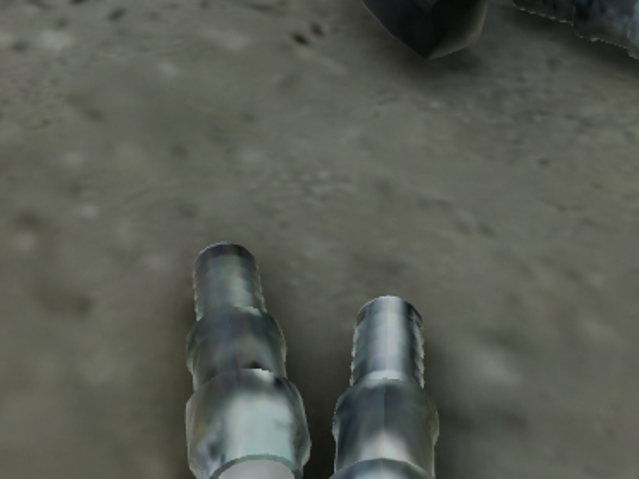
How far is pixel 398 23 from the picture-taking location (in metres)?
0.205

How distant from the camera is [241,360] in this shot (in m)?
0.133

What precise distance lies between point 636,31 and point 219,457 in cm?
13.9

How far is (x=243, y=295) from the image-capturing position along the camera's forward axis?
0.484 feet

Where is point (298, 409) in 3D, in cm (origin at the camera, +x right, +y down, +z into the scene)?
(-0.3, 2.4, 12.9)

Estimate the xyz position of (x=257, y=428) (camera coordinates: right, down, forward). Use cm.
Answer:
(-0.8, 2.5, 12.3)

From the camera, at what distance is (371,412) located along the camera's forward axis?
12.6 centimetres

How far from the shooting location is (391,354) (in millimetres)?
136

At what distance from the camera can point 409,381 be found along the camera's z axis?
133 mm

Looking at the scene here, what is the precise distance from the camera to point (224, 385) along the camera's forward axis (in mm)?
128

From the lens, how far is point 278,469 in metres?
0.121

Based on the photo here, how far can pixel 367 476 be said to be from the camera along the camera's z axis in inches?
4.55

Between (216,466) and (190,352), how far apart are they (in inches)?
0.95

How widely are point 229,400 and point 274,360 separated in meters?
0.013

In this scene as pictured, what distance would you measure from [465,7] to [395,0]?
0.015 m

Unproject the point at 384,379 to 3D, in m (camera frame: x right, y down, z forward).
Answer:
(0.009, 0.020, 0.129)
